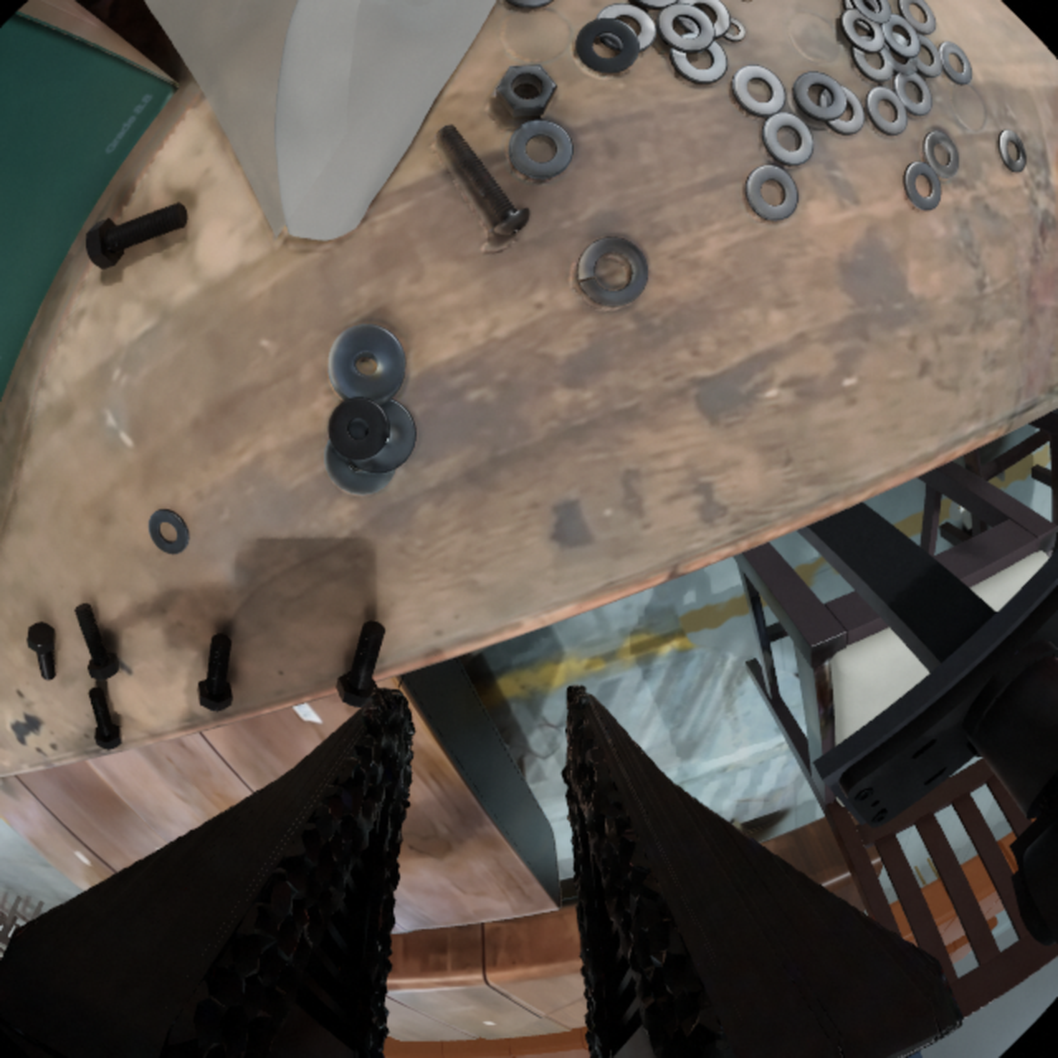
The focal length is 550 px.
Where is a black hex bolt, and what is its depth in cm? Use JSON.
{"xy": [214, 693], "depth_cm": 17.5}
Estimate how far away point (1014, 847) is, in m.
0.147
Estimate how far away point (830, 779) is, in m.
0.217
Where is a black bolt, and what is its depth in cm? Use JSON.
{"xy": [500, 207], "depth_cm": 11.7}
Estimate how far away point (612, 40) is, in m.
0.101
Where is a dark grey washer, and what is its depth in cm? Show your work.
Position in the image: (402, 445)
Edges: (369, 472), (408, 410)
Apparent span = √((408 - 369)² + (472 - 410)²) = 73 px
True span ≈ 2.0 cm
Distance from the camera = focal length · true span / apparent span = 550 · 2.0 / 73 = 15.1 cm
